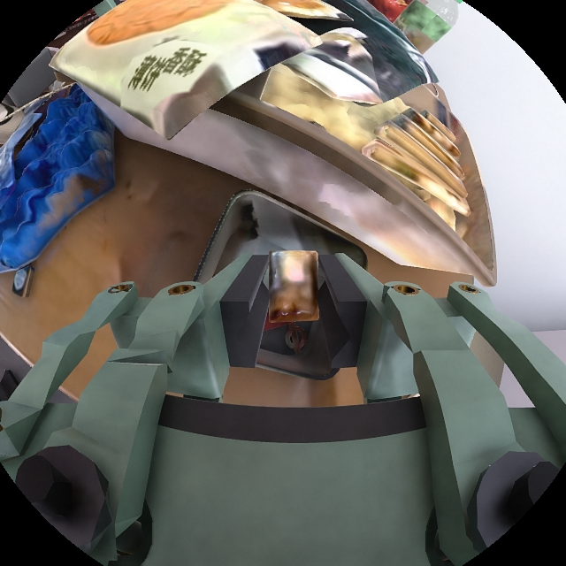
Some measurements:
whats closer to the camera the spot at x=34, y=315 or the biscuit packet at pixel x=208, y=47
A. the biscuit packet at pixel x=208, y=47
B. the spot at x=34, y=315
A
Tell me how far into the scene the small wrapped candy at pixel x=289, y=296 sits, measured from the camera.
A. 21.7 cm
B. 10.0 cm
B
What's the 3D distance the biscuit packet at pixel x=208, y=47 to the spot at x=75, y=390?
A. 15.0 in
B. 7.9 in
B
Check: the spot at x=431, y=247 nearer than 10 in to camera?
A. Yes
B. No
A
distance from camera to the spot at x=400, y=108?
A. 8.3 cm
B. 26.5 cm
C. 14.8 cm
C
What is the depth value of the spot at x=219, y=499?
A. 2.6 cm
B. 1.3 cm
B
